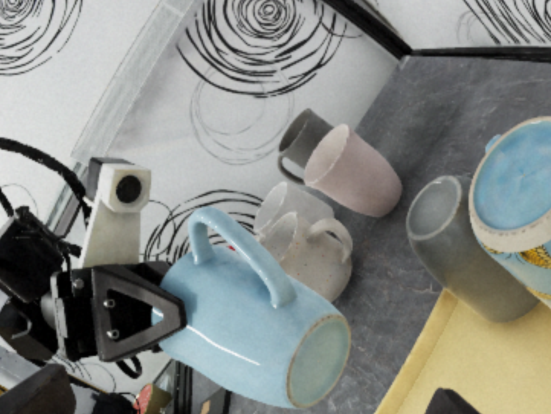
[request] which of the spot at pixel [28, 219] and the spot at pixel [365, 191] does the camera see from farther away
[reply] The spot at pixel [365, 191]
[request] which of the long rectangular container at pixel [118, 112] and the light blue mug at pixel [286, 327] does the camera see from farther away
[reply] The long rectangular container
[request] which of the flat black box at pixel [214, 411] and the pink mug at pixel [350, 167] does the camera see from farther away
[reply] The flat black box
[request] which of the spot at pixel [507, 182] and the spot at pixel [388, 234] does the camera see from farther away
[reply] The spot at pixel [388, 234]
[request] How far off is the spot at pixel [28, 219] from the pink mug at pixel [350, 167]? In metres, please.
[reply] Approx. 0.328 metres
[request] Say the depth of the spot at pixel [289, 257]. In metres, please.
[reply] Approx. 0.468 metres
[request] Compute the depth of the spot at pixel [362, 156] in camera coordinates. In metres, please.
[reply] Approx. 0.476 metres
